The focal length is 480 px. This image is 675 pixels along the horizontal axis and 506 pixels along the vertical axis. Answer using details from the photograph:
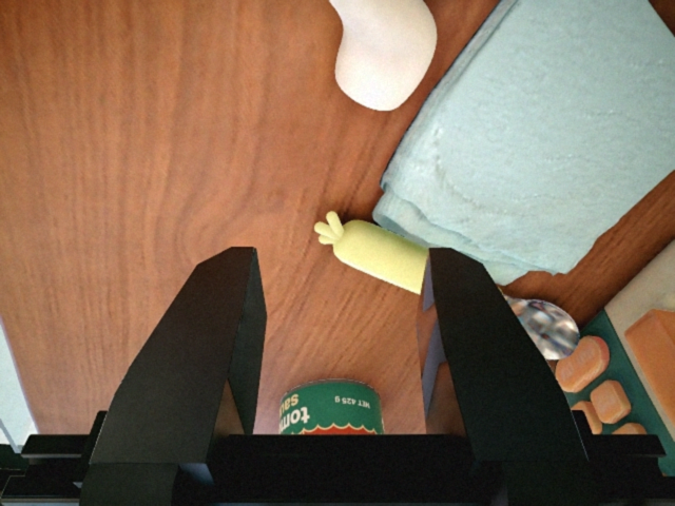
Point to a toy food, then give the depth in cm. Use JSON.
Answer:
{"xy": [389, 49], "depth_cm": 12.7}

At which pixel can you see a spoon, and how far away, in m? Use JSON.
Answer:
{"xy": [393, 257], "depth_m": 0.199}

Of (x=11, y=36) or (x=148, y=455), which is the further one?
(x=11, y=36)

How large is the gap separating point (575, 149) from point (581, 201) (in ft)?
0.09

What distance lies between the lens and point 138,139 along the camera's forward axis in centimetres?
17.1

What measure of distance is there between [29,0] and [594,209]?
0.681 feet

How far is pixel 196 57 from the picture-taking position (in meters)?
0.15

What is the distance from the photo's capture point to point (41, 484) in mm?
71

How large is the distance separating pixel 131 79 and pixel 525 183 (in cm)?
14.5

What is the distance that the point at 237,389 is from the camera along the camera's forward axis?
81 millimetres

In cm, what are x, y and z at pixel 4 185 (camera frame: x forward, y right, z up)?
(18.2, -12.5, 2.6)

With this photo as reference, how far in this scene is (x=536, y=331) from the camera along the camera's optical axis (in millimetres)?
251

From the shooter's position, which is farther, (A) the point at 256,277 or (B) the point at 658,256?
(B) the point at 658,256

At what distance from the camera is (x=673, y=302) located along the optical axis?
0.21 metres

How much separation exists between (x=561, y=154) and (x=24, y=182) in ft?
0.66

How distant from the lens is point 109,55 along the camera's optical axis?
5.86 inches

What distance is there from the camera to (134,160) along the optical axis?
17.7 cm

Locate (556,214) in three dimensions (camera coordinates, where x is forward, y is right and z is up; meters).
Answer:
(0.196, 0.089, 0.016)

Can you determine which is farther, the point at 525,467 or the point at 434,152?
the point at 434,152
